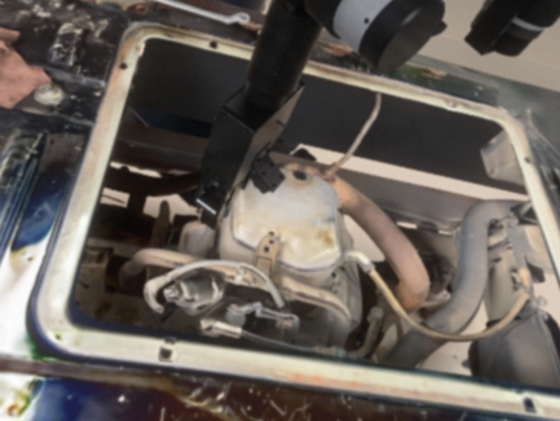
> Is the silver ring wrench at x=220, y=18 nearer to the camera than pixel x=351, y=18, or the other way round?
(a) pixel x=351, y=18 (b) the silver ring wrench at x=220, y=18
(a) pixel x=351, y=18
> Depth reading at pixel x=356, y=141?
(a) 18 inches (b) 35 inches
(b) 35 inches
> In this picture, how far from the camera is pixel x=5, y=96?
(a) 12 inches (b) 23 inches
(b) 23 inches
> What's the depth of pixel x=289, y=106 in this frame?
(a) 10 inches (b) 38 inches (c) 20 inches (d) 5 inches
(c) 20 inches
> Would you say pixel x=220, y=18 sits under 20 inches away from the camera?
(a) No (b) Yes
(a) No
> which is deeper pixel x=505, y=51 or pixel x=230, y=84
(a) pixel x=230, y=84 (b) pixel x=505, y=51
(a) pixel x=230, y=84
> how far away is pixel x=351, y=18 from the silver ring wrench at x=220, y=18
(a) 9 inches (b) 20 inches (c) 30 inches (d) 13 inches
(b) 20 inches
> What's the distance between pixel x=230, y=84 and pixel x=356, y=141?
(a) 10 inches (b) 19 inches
(a) 10 inches
